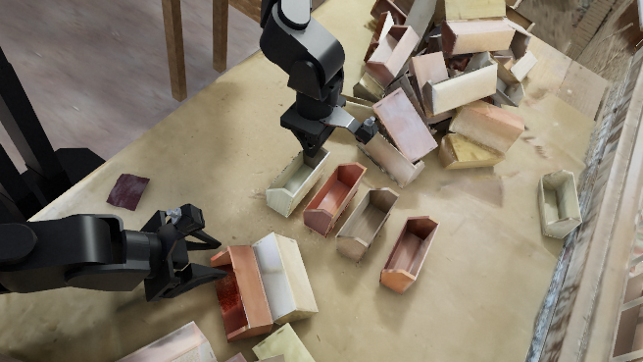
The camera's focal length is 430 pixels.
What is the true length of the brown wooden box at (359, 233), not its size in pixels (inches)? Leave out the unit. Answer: 5.3
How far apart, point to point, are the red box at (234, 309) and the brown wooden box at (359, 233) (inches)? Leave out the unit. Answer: 9.5
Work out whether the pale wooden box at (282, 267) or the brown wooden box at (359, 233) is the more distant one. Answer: brown wooden box
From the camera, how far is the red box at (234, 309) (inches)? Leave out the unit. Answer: 24.1
